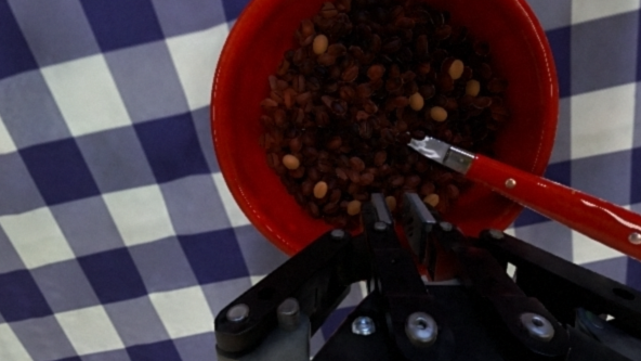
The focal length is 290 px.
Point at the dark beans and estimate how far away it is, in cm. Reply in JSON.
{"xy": [376, 171], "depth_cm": 17.3}
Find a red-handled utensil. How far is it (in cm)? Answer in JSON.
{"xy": [585, 209], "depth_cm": 13.0}
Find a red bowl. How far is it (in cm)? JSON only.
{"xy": [270, 10], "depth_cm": 12.4}
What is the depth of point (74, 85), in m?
0.18
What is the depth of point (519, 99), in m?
0.15
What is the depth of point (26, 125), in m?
0.19
